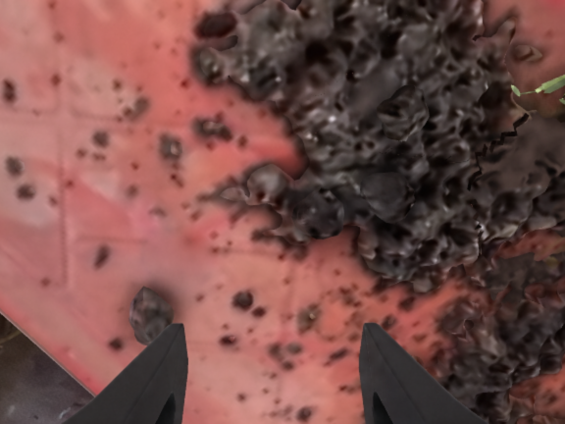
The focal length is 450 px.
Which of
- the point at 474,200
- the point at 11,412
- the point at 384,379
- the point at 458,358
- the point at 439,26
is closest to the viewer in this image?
the point at 384,379

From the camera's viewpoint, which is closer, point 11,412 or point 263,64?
point 263,64

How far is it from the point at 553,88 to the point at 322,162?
84 mm

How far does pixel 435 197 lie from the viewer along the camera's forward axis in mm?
170

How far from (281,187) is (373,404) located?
0.09m

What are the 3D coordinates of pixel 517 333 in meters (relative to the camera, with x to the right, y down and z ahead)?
(0.099, 0.051, 0.192)

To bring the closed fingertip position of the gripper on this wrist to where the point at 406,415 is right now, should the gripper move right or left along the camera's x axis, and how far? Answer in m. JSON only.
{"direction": "right", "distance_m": 0.022}

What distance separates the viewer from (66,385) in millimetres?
1059

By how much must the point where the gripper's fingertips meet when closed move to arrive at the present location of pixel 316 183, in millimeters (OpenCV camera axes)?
(15, -42, 64)

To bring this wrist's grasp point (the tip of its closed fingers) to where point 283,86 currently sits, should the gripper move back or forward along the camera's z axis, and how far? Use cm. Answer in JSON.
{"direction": "forward", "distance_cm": 5.4}

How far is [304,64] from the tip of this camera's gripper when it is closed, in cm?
9.8

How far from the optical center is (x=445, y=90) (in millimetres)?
159

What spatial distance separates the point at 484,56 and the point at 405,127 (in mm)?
40

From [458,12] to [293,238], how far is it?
0.323 ft

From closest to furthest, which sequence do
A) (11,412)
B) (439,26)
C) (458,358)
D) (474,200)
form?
(439,26) → (474,200) → (458,358) → (11,412)

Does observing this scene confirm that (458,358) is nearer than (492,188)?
No

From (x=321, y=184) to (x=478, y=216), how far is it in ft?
0.20

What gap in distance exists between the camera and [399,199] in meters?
0.16

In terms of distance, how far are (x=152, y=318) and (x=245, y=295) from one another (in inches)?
1.53

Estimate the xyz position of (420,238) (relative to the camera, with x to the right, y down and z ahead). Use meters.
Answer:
(0.053, 0.010, 0.173)

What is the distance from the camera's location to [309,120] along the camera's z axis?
0.16 meters

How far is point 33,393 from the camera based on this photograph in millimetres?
1063

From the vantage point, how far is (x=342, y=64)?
0.504 feet

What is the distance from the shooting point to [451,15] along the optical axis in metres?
0.15

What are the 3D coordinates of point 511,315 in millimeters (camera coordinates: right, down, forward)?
(96, 44, 191)

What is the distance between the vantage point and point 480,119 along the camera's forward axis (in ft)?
0.53

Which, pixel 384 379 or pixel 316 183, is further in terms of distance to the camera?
pixel 316 183
